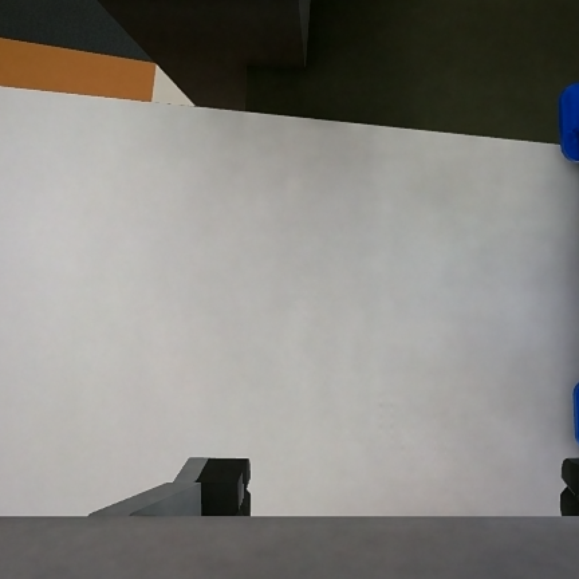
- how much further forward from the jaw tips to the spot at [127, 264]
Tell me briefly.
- Estimated 22.7 centimetres.
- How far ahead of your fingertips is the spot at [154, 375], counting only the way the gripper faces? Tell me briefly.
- Roughly 22.5 centimetres.
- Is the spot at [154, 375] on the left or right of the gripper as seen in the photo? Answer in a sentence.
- Pretty sure it's left.
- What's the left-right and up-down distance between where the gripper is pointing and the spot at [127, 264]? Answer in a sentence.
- I'd say 15.0 centimetres left and 4.0 centimetres up.
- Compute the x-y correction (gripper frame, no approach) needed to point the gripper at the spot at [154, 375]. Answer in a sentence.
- You'd move 13.5 centimetres left and 3.1 centimetres down.
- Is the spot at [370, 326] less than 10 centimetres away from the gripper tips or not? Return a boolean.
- False
